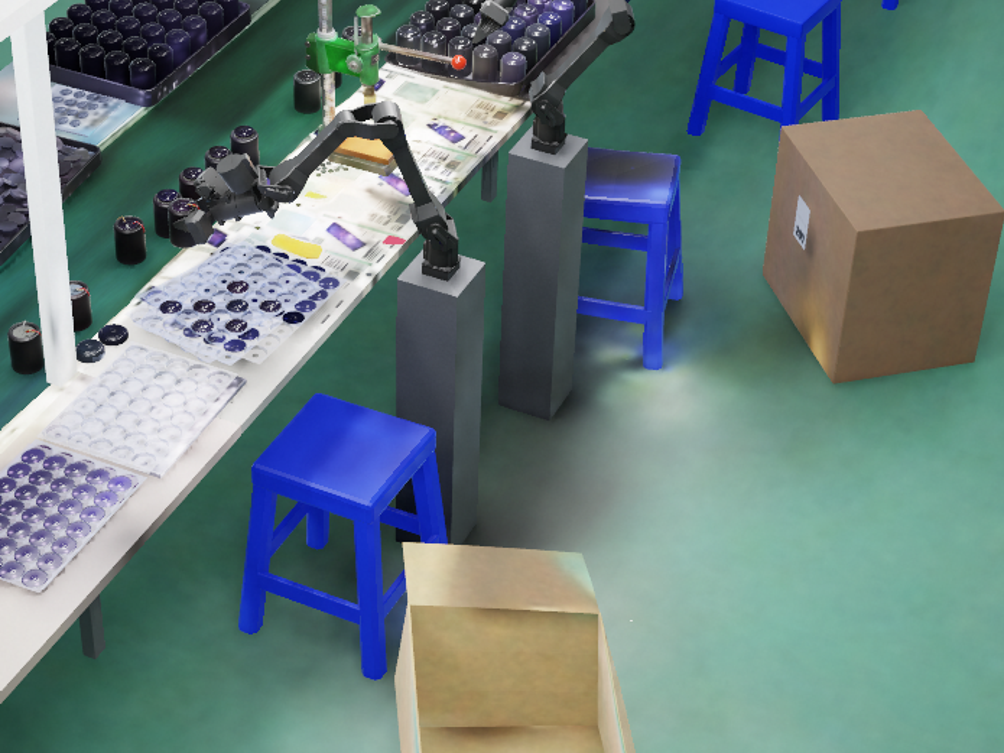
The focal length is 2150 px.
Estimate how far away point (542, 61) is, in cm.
516.8
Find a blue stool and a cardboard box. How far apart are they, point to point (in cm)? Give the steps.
Blue stool: pixel (373, 455), depth ≈ 446.3 cm
Cardboard box: pixel (906, 250), depth ≈ 528.2 cm
Gap in the image plane ≈ 132.3 cm
Depth gap = 528.2 - 446.3 = 81.9 cm
Straight-line distance = √(gap in the image plane² + depth gap²) = √(132.3² + 81.9²) = 155.6 cm
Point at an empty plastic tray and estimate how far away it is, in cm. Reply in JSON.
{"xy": [169, 370], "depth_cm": 417.9}
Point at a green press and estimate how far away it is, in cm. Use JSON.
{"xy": [343, 55], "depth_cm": 471.0}
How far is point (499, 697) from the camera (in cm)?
442.0
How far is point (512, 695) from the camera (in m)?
4.418
